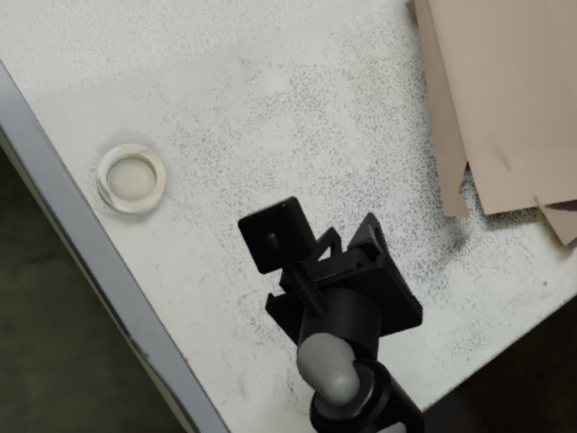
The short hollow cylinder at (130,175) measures 62 mm across.
